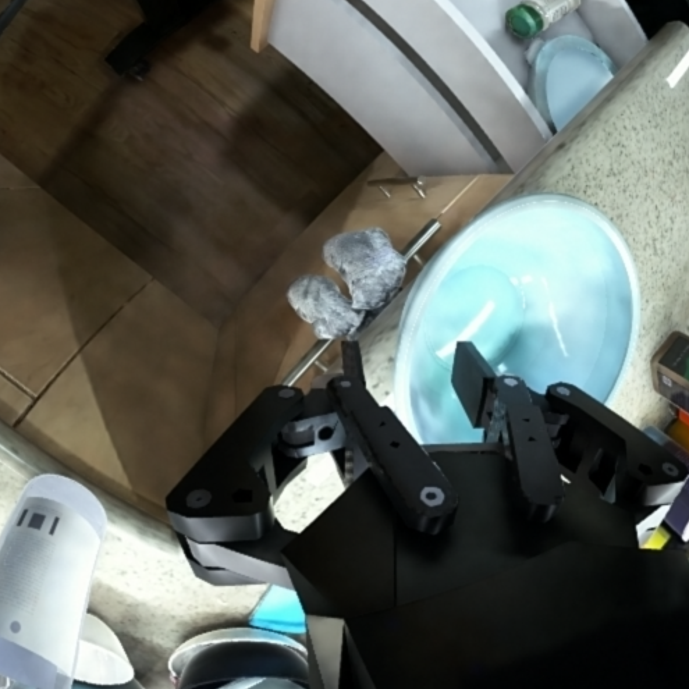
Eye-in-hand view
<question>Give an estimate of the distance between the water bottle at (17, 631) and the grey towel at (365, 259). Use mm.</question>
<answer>370</answer>
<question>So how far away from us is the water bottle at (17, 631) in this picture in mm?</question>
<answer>117</answer>
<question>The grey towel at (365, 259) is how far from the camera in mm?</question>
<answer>337</answer>
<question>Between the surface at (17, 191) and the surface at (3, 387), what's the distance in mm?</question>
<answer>627</answer>
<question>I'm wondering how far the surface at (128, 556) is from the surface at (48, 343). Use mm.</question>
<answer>291</answer>
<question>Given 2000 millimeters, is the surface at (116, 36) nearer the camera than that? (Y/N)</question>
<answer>Y</answer>
